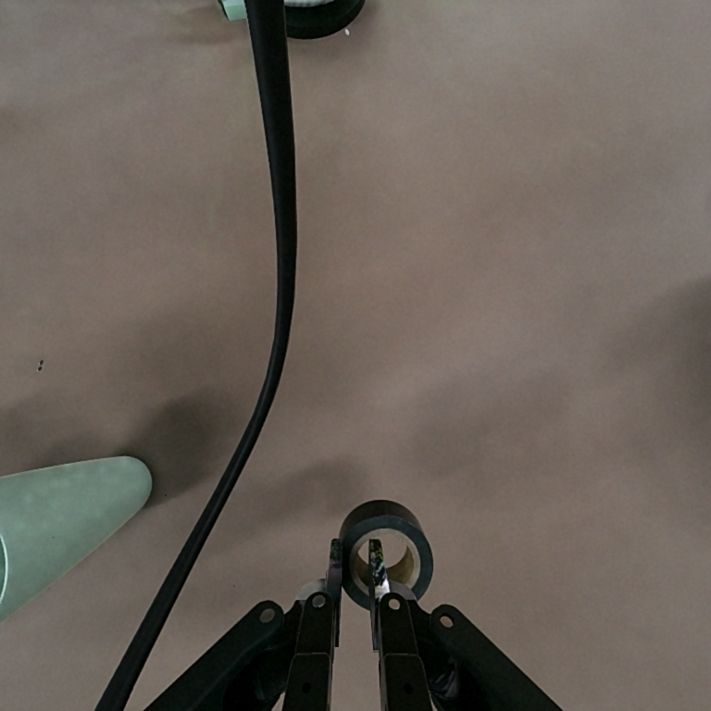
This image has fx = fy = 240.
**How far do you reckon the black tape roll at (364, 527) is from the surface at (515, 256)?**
about 27cm

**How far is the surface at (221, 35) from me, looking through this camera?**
about 27cm

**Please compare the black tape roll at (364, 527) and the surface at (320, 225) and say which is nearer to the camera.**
the black tape roll at (364, 527)

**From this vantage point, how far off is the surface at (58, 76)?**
about 26cm

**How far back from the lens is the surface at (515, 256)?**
about 24cm

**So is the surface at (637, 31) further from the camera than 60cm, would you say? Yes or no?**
no

